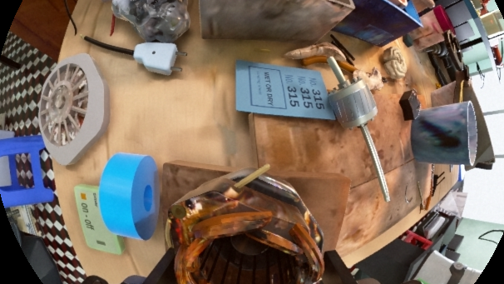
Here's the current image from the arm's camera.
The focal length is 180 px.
Prompt: Which is more near to the fingers, the bag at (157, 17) or the blue sandpaper sheet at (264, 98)?
Response: The blue sandpaper sheet

Prompt: Looking at the wrist camera feed, what's the up/down separation between the light grey fan grille and the gripper's pointing line? Round it.
Response: 9 cm up

Prompt: What's the hand-relative offset to the spot at (209, 37)? Round it.
Response: 5 cm left, 18 cm up and 8 cm forward

Prompt: How much should the hand move in the plane perpendicular to the gripper's axis to point right at the spot at (442, 150)? Round it.
Response: 27 cm right and 5 cm up

Prompt: How far forward of the tool tip is the spot at (442, 150), along the tool axis? Round it.
Response: 7 cm

Prompt: Compared with the jaws, is the light grey fan grille on the left or the right?
Response: Left

Prompt: Please estimate the fingertips' distance from the spot at (236, 33). Round it.
Response: 20 cm

